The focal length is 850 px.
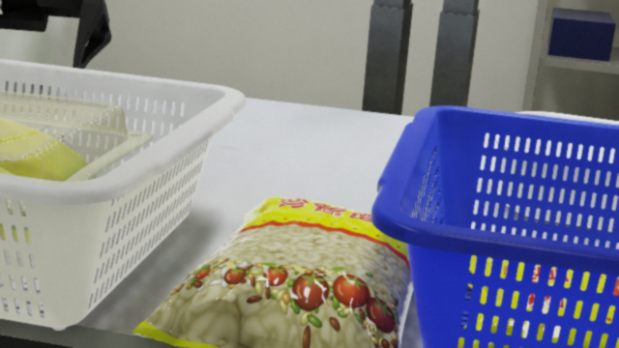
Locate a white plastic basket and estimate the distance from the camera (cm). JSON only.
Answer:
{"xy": [98, 264], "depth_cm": 47.9}

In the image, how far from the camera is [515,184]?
0.625 m

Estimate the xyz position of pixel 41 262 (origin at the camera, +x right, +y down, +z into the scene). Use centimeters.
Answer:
(-14.4, 4.8, 45.7)

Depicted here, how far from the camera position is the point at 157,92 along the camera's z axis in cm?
65.8

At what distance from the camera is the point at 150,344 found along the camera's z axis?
1.635ft

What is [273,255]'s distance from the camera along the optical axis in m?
0.499

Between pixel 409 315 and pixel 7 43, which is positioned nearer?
pixel 409 315

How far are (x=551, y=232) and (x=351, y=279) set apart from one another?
0.209 m

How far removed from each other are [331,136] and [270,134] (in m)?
0.066

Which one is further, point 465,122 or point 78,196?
point 465,122

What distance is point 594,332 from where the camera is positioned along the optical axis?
1.351 feet

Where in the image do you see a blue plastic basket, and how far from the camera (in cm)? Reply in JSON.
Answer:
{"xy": [443, 252], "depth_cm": 41.0}

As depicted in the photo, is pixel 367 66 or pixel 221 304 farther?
pixel 367 66

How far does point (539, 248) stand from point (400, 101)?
87.0 cm

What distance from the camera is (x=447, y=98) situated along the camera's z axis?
1.164m

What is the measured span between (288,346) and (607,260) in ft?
0.578

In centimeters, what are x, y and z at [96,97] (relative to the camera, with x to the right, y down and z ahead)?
(-16.8, -6.0, 66.8)

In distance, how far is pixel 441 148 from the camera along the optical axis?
24.47 inches

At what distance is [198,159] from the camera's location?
616 mm
